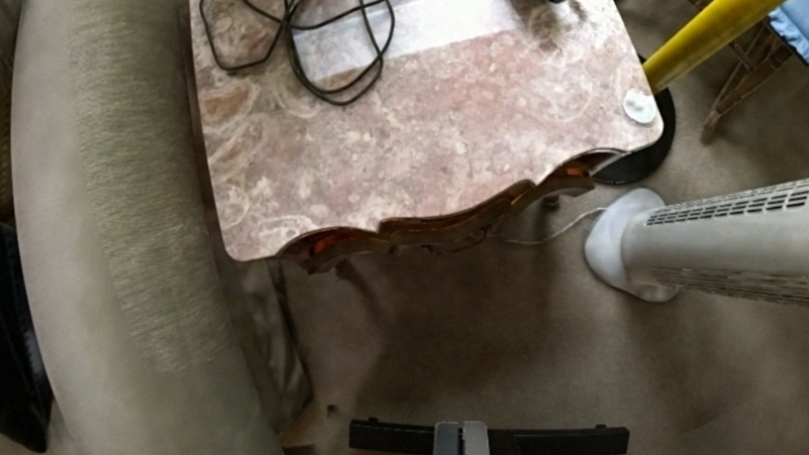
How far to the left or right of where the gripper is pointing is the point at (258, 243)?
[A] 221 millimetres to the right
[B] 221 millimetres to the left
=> [B] 221 millimetres to the left
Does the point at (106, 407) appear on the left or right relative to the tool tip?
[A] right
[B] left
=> [B] left
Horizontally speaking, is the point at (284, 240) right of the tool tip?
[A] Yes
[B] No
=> [B] No
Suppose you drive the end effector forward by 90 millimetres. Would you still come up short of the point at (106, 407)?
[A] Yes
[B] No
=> [A] Yes
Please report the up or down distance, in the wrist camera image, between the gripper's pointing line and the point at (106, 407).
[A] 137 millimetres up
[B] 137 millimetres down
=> [B] 137 millimetres down
